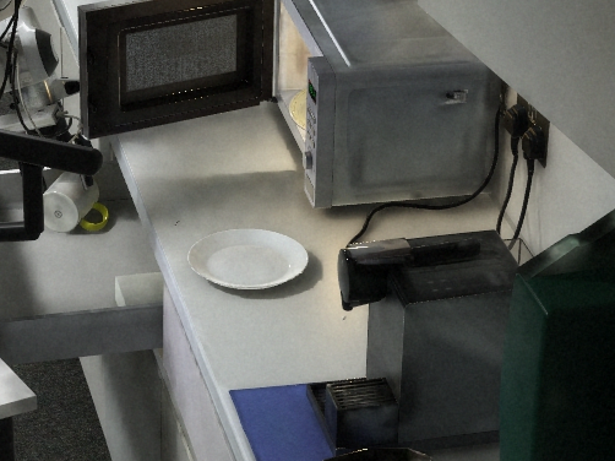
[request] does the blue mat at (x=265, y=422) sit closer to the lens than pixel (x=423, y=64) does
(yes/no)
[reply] Yes.
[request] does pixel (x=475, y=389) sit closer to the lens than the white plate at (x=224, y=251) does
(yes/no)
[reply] Yes.
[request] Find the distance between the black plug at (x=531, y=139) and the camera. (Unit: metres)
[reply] Depth: 3.45 m.
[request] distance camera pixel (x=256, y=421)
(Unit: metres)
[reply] Roughly 3.10 m.
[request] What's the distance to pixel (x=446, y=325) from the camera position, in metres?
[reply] Around 2.96 m.
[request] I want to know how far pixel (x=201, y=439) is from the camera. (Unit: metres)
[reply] Roughly 3.36 m from the viewpoint.
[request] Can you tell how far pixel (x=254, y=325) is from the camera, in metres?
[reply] Approximately 3.34 m.
